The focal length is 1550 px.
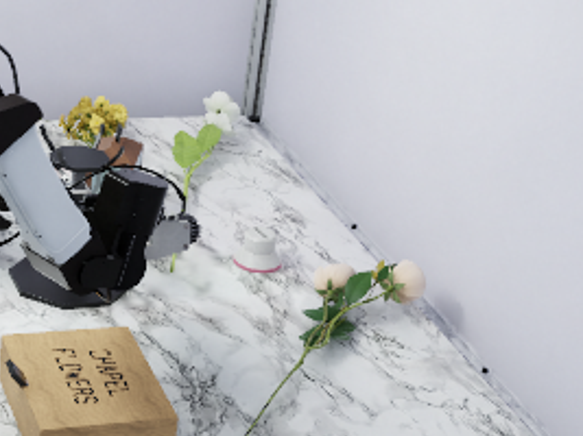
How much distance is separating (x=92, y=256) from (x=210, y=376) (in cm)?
29.4

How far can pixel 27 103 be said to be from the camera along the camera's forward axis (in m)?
1.469

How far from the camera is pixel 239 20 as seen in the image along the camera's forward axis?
264.1cm

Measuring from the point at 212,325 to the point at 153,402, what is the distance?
30.3 centimetres

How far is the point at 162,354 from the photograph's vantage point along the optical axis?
189.3 cm

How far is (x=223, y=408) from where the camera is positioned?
1798 mm

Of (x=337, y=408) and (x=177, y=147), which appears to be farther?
(x=177, y=147)

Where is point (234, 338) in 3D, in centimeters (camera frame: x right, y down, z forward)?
(-7.2, 15.3, 195.1)

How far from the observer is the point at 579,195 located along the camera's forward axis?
1801 mm

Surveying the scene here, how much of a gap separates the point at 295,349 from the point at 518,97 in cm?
42.0

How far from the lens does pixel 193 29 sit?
261.6 centimetres

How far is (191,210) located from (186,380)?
48.3 centimetres

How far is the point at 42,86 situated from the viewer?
8.401 ft

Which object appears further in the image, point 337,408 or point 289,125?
point 289,125

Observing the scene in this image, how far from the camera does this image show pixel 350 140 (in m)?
2.373

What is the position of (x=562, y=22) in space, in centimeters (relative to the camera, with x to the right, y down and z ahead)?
(31.8, -22.9, 182.0)

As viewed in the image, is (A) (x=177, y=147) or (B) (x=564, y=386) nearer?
(B) (x=564, y=386)
